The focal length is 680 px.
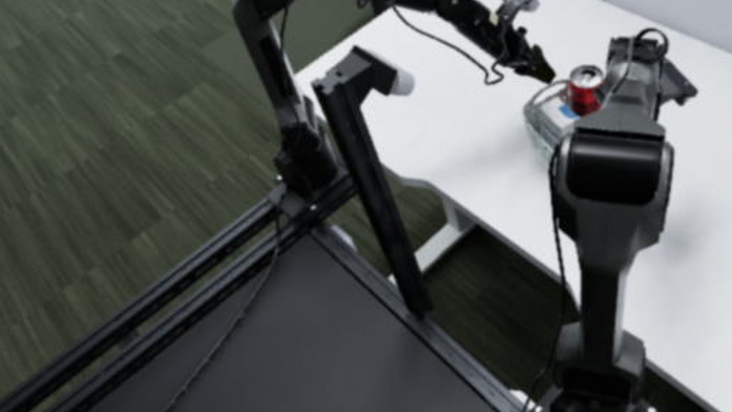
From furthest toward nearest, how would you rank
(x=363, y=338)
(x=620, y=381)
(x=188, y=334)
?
(x=188, y=334) > (x=363, y=338) > (x=620, y=381)

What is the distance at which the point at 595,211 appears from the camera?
0.557 m

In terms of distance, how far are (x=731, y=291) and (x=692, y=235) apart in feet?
0.338

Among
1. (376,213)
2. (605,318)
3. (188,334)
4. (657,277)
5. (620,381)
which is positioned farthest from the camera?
(188,334)

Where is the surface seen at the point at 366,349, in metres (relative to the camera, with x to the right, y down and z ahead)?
(0.006, 0.210, 1.038)

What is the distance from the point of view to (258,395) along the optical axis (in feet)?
3.422

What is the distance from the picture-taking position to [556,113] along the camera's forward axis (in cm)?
106.0

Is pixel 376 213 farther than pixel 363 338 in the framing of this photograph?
No

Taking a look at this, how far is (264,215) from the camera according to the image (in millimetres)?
1224

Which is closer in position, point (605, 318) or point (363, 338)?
point (605, 318)

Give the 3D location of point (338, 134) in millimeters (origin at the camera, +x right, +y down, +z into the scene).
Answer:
(-28, -79, 749)

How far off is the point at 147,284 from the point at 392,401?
141.4 cm

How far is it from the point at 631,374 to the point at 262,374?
563 millimetres

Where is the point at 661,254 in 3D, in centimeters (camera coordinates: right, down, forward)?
(44.6, 7.4, 98.5)

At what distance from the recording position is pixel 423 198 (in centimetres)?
212.6

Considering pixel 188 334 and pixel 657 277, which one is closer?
pixel 657 277

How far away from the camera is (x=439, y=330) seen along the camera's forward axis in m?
1.030

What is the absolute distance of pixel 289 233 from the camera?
118.0 cm

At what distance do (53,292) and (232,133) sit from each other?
29.82 inches

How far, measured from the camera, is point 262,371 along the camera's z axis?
106.5 cm

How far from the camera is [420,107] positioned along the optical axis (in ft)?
4.282

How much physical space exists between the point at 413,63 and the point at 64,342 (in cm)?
141.0

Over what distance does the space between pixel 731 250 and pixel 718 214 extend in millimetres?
66
